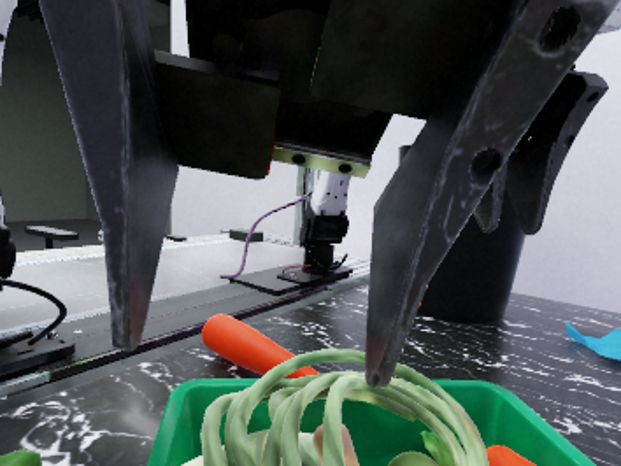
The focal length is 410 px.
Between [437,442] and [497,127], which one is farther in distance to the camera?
[437,442]

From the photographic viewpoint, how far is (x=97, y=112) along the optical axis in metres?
0.106

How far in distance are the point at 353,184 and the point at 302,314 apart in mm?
604

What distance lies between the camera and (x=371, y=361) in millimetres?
139

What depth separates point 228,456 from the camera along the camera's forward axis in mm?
177

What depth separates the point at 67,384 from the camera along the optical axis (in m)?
0.396

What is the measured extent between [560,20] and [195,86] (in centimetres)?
10.1

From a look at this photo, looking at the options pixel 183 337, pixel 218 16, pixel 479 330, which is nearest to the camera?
pixel 218 16

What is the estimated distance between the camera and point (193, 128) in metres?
0.153

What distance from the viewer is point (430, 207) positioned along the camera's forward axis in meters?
0.119

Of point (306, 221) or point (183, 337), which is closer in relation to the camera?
point (183, 337)

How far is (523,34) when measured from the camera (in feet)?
0.319

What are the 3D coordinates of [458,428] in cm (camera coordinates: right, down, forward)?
(9.3, 12.5, 25.0)

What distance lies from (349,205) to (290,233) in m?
0.348

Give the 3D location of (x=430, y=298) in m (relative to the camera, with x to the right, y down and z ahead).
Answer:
(0.193, 0.111, 0.658)

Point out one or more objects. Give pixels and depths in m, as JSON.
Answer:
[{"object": "orange carrot", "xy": [255, 353], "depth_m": 0.398}]

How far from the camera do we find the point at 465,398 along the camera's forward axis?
0.302m

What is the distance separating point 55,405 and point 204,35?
35.3cm
